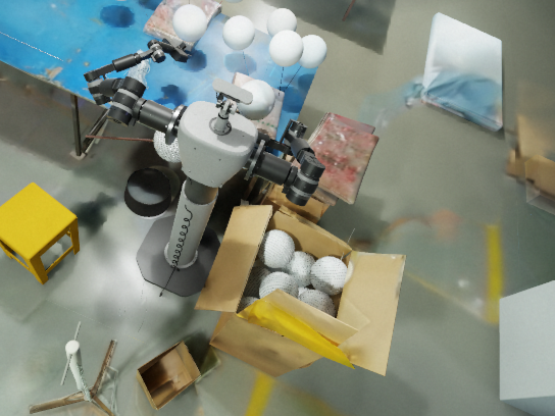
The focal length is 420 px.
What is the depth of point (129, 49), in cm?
259.2
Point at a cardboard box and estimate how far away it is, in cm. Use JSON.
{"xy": [370, 290], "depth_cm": 195.4}
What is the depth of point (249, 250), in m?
2.101
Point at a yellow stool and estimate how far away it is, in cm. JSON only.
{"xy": [19, 220], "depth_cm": 213.9}
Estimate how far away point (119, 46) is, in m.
2.585
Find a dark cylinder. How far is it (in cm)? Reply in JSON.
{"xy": [149, 196], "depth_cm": 274.3}
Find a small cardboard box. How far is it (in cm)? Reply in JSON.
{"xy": [161, 374], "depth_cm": 235.6}
